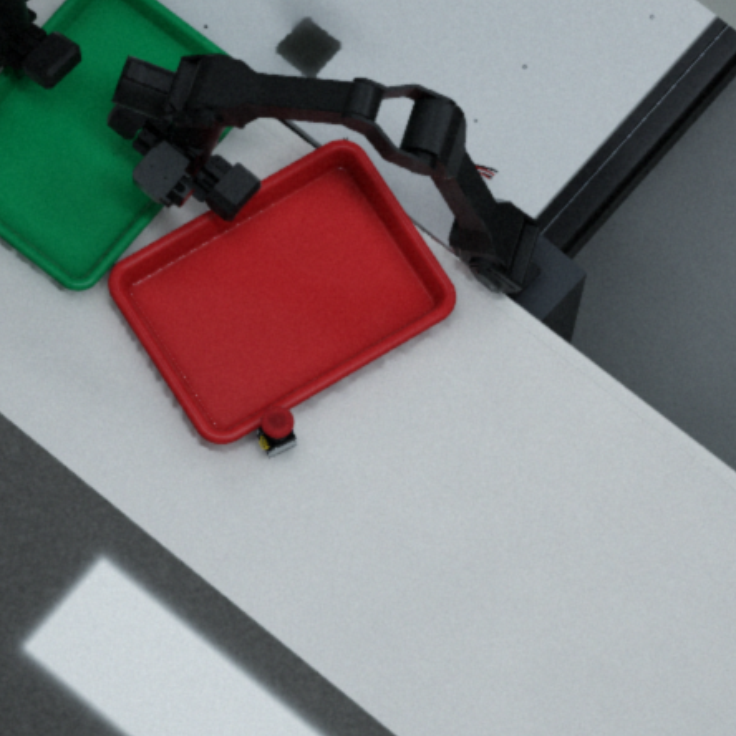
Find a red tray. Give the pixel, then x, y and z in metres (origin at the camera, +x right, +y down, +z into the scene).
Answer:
(330, 315), at (-0.043, -0.061, 4.435)

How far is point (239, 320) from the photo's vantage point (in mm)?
4431

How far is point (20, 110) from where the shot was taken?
450.7 centimetres

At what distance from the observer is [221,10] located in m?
4.572

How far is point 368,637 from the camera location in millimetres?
4318

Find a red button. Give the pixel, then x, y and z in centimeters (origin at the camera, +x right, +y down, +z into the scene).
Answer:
(274, 438), at (-10.6, 8.0, 433.6)

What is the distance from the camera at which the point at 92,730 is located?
417.9cm

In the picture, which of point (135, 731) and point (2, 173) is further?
point (2, 173)

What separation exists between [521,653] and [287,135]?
683mm

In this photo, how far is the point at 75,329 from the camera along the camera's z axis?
4.427 meters

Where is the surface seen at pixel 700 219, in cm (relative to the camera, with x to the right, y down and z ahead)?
(46.0, -20.5, 528.9)

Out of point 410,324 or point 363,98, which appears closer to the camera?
point 363,98

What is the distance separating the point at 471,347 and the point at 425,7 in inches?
17.19

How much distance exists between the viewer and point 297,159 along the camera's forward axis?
446.6cm

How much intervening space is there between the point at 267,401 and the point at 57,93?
456 mm

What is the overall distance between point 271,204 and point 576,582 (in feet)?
1.882

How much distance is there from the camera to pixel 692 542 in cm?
436.3

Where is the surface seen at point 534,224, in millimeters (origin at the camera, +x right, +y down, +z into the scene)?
(193, -166, 4425)
